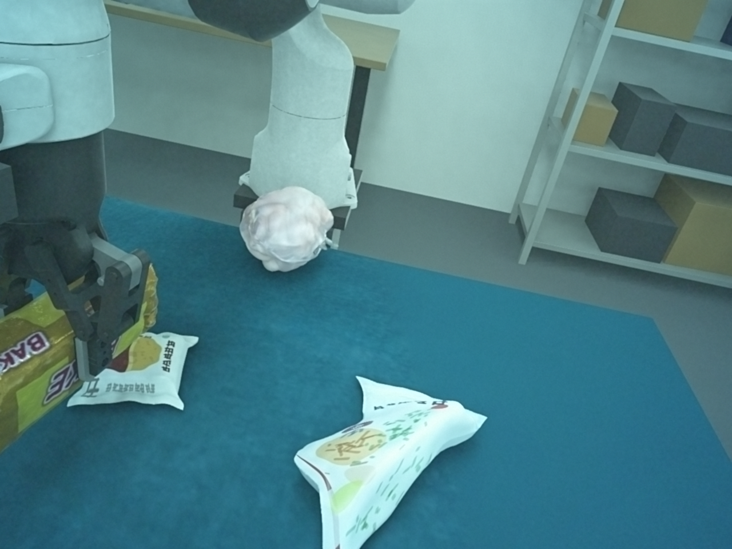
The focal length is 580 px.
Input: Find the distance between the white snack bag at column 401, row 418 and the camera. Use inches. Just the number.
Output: 18.5
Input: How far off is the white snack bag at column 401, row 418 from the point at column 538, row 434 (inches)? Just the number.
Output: 7.0
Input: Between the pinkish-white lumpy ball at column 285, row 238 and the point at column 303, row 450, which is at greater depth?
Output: pinkish-white lumpy ball at column 285, row 238
